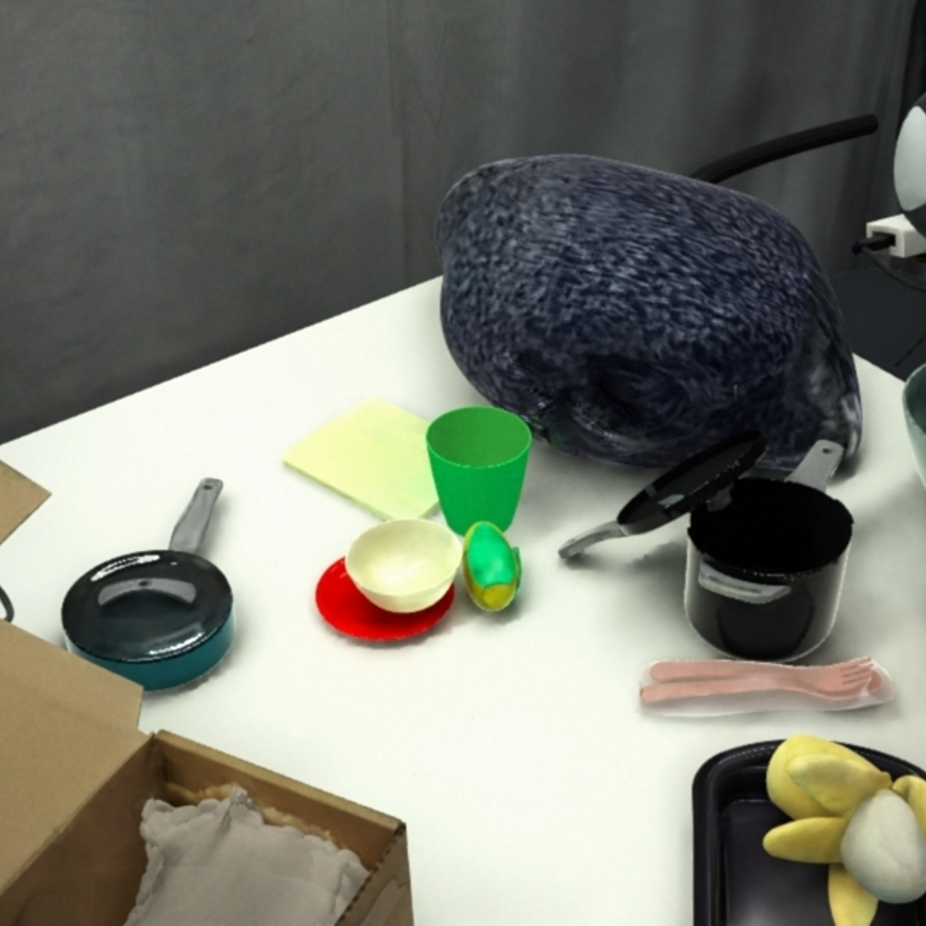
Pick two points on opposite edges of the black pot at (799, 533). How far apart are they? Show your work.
True size ≈ 10.8 cm
Edge pixels: (687, 549), (847, 553)
Size in pixels = √((847 − 687)² + (553 − 549)²) = 160 px
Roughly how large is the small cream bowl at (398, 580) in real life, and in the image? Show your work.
True size ≈ 8.0 cm
Edge pixels: (345, 565), (460, 565)
Size in pixels = 460 − 345 = 115 px
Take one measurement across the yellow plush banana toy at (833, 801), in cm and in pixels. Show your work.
True size ≈ 12.0 cm
Edge pixels: (780, 745), (921, 895)
Size in pixels = √((921 − 780)² + (895 − 745)²) = 206 px
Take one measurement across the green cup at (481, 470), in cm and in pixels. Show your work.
True size ≈ 6.9 cm
Edge pixels: (432, 476), (526, 465)
Size in pixels = √((526 − 432)² + (476 − 465)²) = 95 px
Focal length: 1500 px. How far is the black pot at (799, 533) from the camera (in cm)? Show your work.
Depth = focal length × true size ÷ size in pixels = 1500 × 10.8 ÷ 160 = 101.3 cm
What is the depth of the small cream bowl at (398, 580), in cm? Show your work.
Depth = focal length × true size ÷ size in pixels = 1500 × 8.0 ÷ 115 = 104.3 cm
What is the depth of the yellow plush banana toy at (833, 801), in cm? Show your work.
Depth = focal length × true size ÷ size in pixels = 1500 × 12.0 ÷ 206 = 87.4 cm
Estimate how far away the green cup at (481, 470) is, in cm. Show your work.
Depth = focal length × true size ÷ size in pixels = 1500 × 6.9 ÷ 95 = 108.9 cm
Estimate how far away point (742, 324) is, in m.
1.136
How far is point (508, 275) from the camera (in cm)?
114.3
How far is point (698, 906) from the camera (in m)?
0.843
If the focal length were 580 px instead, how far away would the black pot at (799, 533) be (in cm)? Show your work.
Depth = focal length × true size ÷ size in pixels = 580 × 10.8 ÷ 160 = 39.1 cm
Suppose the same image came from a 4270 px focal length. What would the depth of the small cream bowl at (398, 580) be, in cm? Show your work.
Depth = focal length × true size ÷ size in pixels = 4270 × 8.0 ÷ 115 = 297.0 cm
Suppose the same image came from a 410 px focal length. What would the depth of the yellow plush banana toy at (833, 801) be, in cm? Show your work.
Depth = focal length × true size ÷ size in pixels = 410 × 12.0 ÷ 206 = 23.9 cm
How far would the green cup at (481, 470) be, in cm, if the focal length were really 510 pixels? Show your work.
Depth = focal length × true size ÷ size in pixels = 510 × 6.9 ÷ 95 = 37.0 cm
